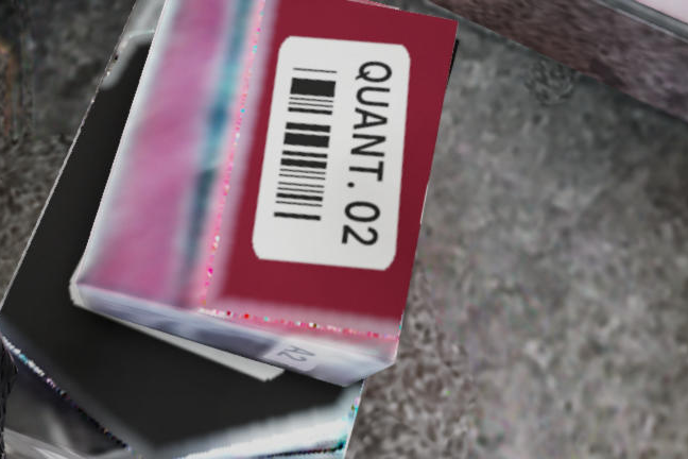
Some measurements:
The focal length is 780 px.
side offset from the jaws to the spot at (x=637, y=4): 0.11 metres right
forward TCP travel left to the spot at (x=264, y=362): 0.02 metres
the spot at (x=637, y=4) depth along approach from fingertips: 0.19 metres
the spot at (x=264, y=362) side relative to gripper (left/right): Left
